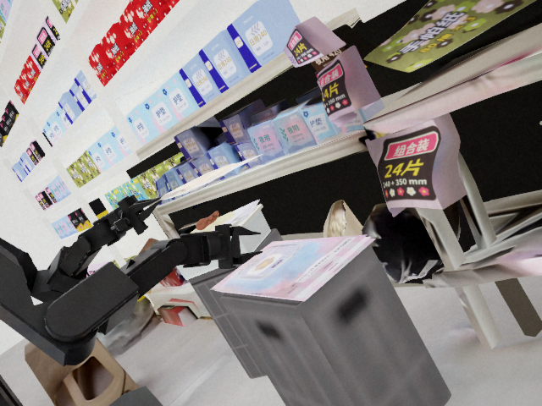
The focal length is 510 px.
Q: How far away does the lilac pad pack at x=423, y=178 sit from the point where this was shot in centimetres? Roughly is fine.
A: 112
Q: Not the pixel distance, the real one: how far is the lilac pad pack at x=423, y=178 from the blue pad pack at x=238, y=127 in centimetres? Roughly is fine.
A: 72
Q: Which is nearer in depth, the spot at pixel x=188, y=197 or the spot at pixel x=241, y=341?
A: spot at pixel x=241, y=341
